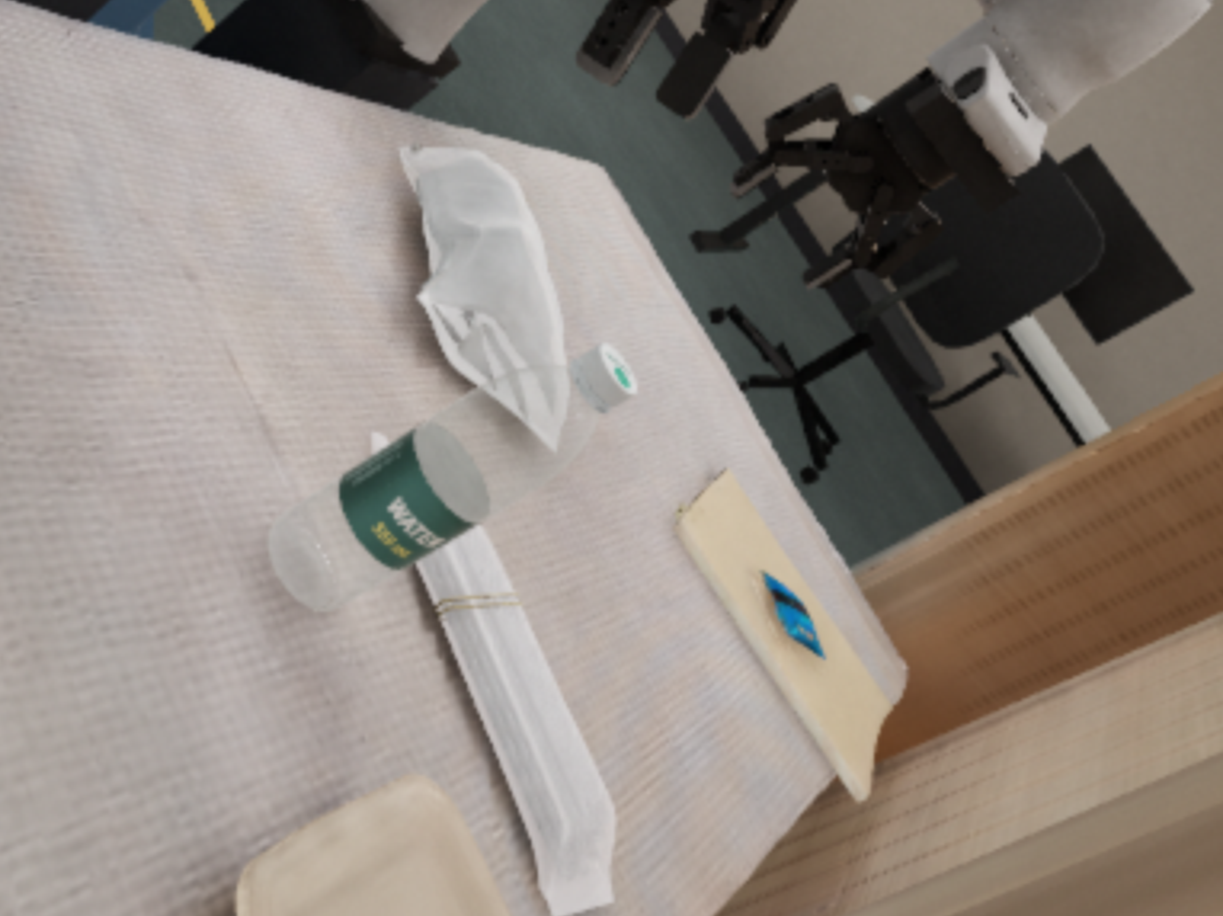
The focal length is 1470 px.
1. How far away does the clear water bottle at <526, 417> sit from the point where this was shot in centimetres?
72.5
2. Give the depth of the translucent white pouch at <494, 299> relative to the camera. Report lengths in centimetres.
109.7
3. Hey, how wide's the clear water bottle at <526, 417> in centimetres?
6.1
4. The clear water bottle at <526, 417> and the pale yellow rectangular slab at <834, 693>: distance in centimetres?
78.2
